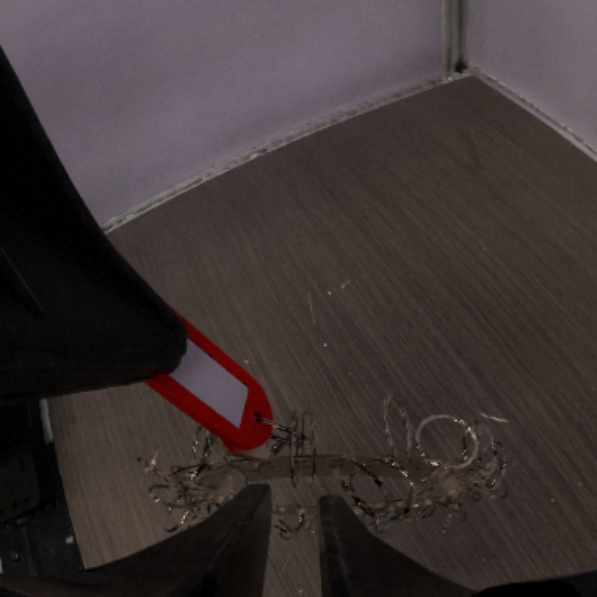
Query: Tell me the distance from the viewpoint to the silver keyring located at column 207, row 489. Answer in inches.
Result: about 7.2 inches
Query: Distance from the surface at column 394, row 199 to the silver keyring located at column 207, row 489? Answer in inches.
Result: about 15.3 inches
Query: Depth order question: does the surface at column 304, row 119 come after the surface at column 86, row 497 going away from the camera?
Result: yes
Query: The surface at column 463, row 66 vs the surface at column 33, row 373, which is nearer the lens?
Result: the surface at column 33, row 373
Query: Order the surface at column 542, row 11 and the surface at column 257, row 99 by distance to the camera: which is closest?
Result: the surface at column 542, row 11
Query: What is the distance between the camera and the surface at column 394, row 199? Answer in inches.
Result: about 19.3 inches
